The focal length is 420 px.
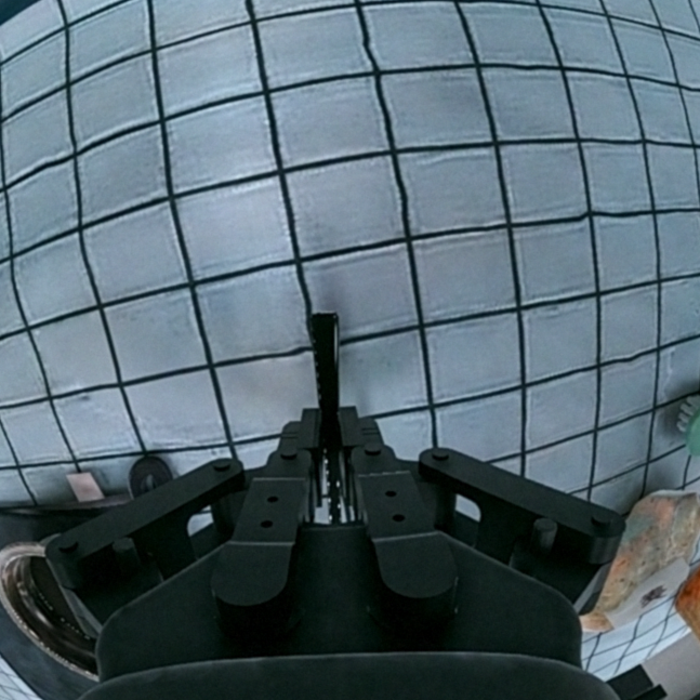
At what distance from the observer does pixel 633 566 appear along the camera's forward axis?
0.193 metres

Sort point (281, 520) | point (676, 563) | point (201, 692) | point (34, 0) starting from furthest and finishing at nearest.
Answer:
point (676, 563), point (34, 0), point (281, 520), point (201, 692)

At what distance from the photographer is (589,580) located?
0.215 ft

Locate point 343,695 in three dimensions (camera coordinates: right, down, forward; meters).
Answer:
(0.000, 0.024, 0.022)

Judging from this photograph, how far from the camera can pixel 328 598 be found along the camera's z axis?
62 millimetres

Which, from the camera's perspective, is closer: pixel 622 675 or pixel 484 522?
pixel 484 522

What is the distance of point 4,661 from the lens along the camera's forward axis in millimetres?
229

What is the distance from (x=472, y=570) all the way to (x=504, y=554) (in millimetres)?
28

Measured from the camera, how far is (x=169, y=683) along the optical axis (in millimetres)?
24

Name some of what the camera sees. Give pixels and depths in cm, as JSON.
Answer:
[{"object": "black spoon", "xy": [328, 409], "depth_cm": 15.5}]

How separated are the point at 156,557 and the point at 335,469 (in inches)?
3.45

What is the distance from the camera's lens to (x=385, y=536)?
0.070 metres

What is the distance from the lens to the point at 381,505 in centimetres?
8.0

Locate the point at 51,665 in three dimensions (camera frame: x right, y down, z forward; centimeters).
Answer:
(-26.4, 28.6, 22.7)

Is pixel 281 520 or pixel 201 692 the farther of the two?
pixel 281 520

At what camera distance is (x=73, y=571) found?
0.063 meters

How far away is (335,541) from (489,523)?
39 millimetres

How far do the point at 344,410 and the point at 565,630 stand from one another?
10.9 centimetres
